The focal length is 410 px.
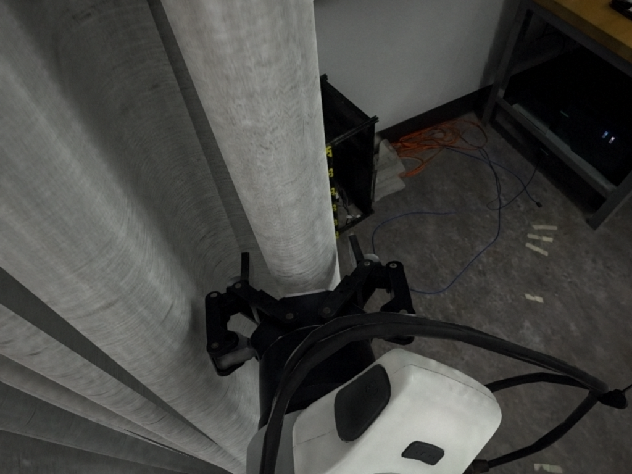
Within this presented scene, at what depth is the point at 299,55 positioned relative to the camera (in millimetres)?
181

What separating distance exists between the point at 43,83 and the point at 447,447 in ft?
0.742

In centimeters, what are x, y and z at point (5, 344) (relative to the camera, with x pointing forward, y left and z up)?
(21.2, 16.1, -5.6)

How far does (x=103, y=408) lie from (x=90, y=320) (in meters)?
0.295

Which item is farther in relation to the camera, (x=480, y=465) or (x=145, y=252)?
(x=480, y=465)

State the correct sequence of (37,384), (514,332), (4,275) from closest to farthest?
(4,275) < (37,384) < (514,332)

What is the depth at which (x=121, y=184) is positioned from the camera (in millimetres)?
229

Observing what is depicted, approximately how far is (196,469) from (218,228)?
94.4 centimetres

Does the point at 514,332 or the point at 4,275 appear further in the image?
the point at 514,332

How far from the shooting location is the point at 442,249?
1.970m

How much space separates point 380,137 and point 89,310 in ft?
7.075

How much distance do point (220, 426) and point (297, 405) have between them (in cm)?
25.5

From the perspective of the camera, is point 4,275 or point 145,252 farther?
point 4,275

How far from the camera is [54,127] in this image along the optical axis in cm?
16.7

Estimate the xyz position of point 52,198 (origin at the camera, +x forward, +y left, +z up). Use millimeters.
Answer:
(171, 110, 16)

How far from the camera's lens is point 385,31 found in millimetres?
1719

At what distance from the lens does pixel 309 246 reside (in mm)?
294

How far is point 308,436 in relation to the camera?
0.179 metres

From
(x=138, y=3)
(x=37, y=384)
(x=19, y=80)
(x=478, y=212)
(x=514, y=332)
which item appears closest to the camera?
(x=19, y=80)

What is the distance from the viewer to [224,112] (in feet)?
0.611

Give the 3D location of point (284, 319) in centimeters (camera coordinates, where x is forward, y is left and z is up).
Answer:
(27.4, 2.1, -5.5)

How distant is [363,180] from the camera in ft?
6.247

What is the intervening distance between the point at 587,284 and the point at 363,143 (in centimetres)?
118.4
